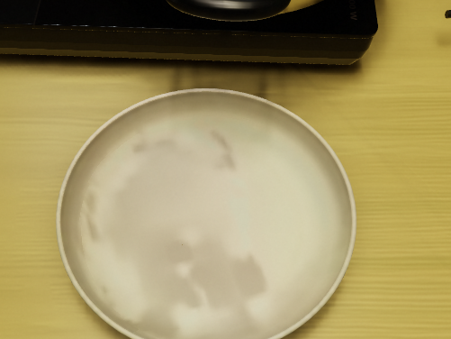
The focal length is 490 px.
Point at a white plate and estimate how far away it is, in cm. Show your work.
Pixel: (209, 218)
Endpoints: (56, 222), (356, 222)
Size in pixels = 356 - 56 = 300 px
True size ≈ 21.3 cm
Depth = focal length · true size / size in pixels = 490 · 21.3 / 300 = 34.8 cm
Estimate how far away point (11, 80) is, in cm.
43.7
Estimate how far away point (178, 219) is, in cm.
37.5
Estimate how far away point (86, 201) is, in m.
0.37
